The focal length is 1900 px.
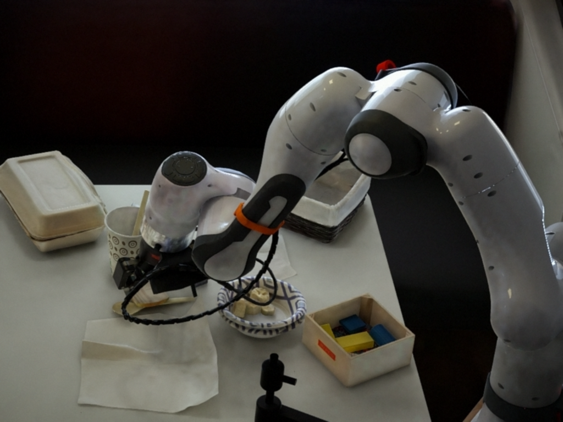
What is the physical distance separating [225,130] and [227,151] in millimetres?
46

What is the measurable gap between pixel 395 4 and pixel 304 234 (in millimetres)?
750

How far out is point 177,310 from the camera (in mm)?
3249

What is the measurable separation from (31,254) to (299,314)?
0.500 metres

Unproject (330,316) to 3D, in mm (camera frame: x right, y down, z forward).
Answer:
(82, 178, 3208)

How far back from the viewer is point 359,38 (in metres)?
4.005

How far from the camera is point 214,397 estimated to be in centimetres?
307.9

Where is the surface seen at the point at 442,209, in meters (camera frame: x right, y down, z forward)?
(0.339, -0.004, 3.998)

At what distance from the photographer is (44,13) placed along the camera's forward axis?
3908mm

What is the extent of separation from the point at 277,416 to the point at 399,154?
408 mm

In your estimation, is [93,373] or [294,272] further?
[294,272]

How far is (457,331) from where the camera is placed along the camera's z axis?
12.941 ft

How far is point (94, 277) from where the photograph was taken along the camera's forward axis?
3304mm

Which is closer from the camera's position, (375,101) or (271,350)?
(375,101)

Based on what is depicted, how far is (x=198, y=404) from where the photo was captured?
3.029 metres

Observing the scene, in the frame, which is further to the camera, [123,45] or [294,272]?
[123,45]

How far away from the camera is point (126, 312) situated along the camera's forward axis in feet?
9.851
